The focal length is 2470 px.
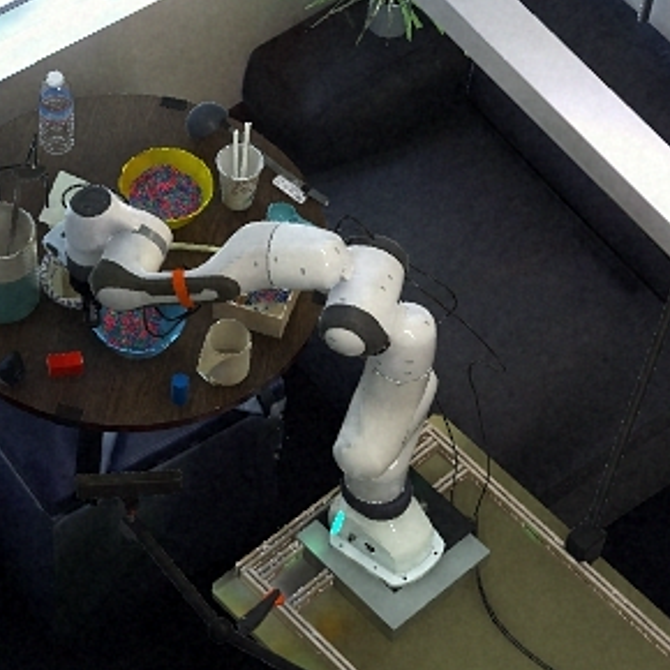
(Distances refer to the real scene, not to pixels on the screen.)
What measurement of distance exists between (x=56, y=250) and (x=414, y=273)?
54.44 inches

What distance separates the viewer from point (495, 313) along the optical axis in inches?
211.18

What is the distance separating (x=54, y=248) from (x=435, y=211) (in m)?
1.491

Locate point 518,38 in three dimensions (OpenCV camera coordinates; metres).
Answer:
(0.235, -0.381, 3.173)

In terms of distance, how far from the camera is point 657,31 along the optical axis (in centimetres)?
539.6

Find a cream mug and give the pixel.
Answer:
[229, 361]

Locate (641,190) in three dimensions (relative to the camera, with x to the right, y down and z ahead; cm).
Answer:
(37.6, -17.7, 304.3)

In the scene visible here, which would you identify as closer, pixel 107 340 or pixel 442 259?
pixel 107 340

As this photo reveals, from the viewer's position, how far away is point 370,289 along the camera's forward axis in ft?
13.041

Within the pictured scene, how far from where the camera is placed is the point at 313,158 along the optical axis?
18.319 ft

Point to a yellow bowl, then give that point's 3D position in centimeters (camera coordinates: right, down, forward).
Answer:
[181,158], at (-29.0, -33.4, 466.6)

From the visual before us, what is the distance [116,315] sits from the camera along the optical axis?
14.724 ft

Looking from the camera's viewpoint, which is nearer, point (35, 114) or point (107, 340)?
point (107, 340)

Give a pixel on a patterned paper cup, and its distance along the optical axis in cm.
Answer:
[232,192], 462.1 cm

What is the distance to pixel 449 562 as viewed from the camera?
451.3 centimetres

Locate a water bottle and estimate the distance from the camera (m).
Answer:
(61,123), 4.637 m

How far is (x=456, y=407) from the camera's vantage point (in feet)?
17.164

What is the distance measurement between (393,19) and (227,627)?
1894 millimetres

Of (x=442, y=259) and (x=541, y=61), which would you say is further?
(x=442, y=259)

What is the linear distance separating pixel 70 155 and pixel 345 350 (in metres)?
0.981

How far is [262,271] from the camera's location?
3.983 meters
